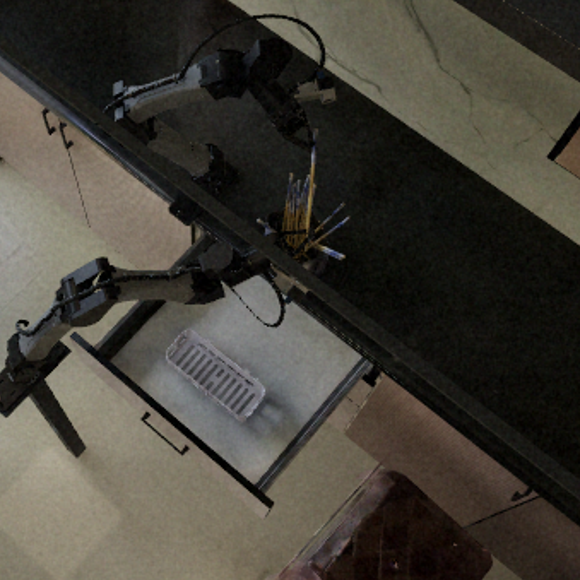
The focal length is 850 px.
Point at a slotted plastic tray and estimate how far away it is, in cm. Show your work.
Position in the image: (182, 348)
Opposite edges: (201, 390), (228, 357)
Span in pixels = sqrt((228 - 201)^2 + (390 - 357)^2) = 43 px
True span: about 11.2 cm
Distance from the camera = focal length * true span / span in pixels = 850 * 11.2 / 43 = 221.4 cm
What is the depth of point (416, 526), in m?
2.24
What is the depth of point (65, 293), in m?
1.63
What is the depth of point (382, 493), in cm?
226.7
